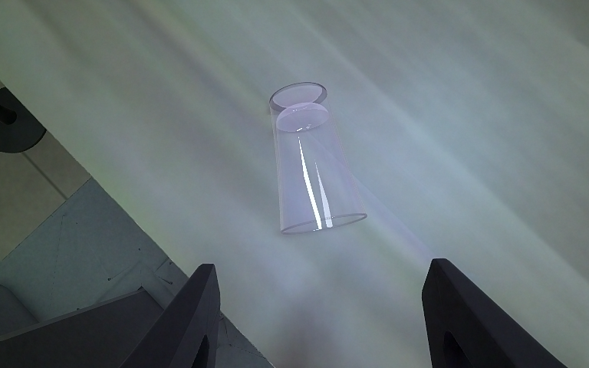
Question: Estimate the distance that separates pixel (191, 153) and the clear shot glass located at (336, 202).
Answer: 7.1 cm

Question: Tell me the distance between the camera and the clear shot glass located at (336, 202).
Answer: 14.0 cm

Question: Length of the straight line joining pixel (413, 167) and pixel (54, 366)?
Answer: 35.4 cm

Question: How much further from the lens than pixel (413, 167) is pixel (54, 366)?
Answer: 17.6 cm

Question: Pixel (191, 153) — depth?
Answer: 17.4 cm

Question: What's the z-distance of pixel (482, 173) from the camera?
Answer: 17.4 cm

Question: distance from camera to pixel (201, 49)?
Answer: 18.1 cm

